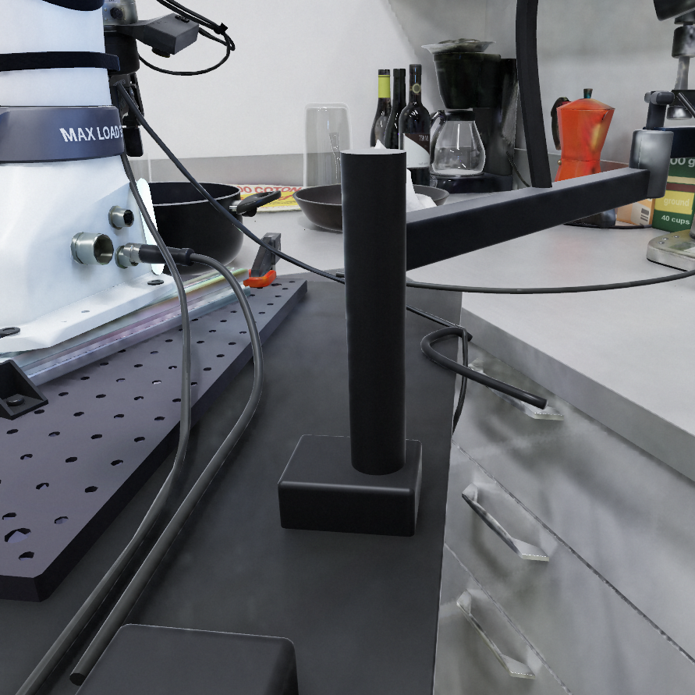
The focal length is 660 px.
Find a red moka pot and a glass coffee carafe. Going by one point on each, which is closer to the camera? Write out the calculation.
Red moka pot: at (582, 152), depth: about 130.1 cm
Glass coffee carafe: at (456, 142), depth: about 169.5 cm
Comparison: 130.1 < 169.5
Closer: red moka pot
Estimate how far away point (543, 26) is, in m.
1.591
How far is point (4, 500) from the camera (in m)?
0.317
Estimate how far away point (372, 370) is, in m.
0.294
